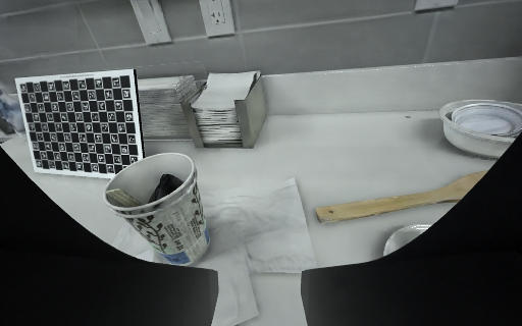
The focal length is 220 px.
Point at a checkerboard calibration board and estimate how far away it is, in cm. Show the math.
Pixel: (97, 143)
Endpoints: (76, 73), (85, 176)
Apparent size = sqrt((85 - 76)**2 + (176 - 73)**2) = 103 px
Physical size ~ 20.4 cm
Distance from the camera = focal length * physical size / apparent size = 220 * 20.4 / 103 = 43.6 cm
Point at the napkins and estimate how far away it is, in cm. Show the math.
Pixel: (209, 137)
Endpoints: (199, 134), (240, 134)
Apparent size = 240 - 199 = 41 px
Physical size ~ 9.5 cm
Distance from the camera = focal length * physical size / apparent size = 220 * 9.5 / 41 = 51.0 cm
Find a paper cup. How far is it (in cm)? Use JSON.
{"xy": [185, 234], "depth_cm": 24.0}
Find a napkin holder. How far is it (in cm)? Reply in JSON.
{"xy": [252, 105], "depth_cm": 46.9}
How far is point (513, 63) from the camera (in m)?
0.443
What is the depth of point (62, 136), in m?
0.461
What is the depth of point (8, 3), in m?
0.579
